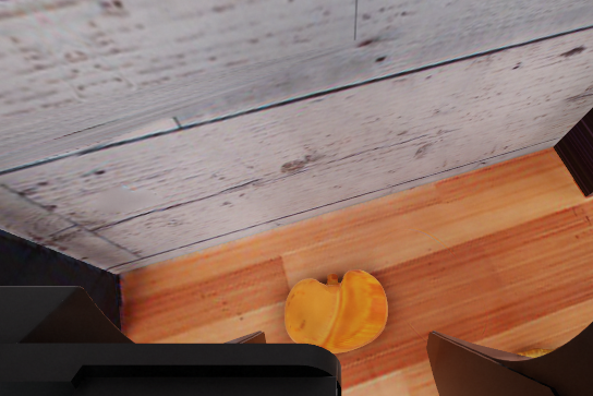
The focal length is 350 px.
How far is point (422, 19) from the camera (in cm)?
11.9
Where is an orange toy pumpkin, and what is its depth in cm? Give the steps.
Pixel: (322, 315)
Opposite edges: (284, 323), (386, 303)
Apparent size = √((386 - 284)² + (323 - 303)²) = 104 px
True size ≈ 6.1 cm
Depth = focal length · true size / apparent size = 350 · 6.1 / 104 = 20.5 cm
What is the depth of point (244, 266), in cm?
23.1
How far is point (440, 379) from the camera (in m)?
0.14
